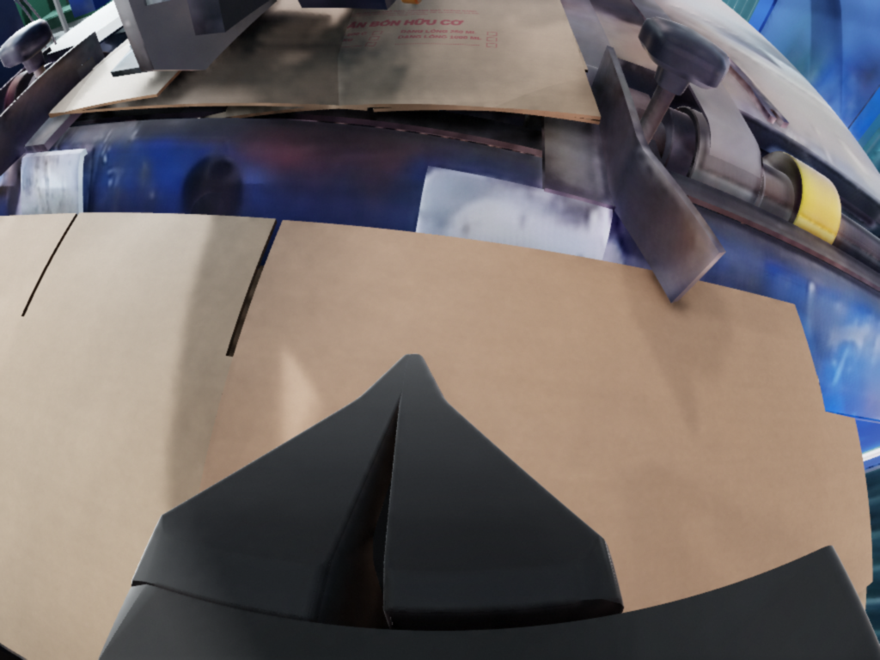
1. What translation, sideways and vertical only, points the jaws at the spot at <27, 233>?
In the wrist camera view, aligning the jaws with the spot at <27, 233> takes a move of 10.8 inches left and 1.1 inches up.
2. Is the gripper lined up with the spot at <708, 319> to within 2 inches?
No.
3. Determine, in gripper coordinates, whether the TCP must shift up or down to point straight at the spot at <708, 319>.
To aim directly at the spot at <708, 319>, the end effector must shift, in its own frame, down.
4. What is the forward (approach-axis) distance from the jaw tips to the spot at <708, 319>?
Depth-wise, along the approach, the spot at <708, 319> lies in front of the fingers by 3.2 inches.
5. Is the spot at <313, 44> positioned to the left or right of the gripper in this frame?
To grasp the spot at <313, 44>, the jaws have to slide left.
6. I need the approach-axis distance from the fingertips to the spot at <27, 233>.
Depth-wise, along the approach, the spot at <27, 233> lies in front of the fingers by 4.0 inches.
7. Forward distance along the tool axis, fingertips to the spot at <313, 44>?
The forward distance from the fingertips along the approach axis to the spot at <313, 44> is 11.5 inches.
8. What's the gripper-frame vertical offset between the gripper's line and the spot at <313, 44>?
The up/down move of the end effector in its own frame that lines it up with the spot at <313, 44> is 5.0 inches up.
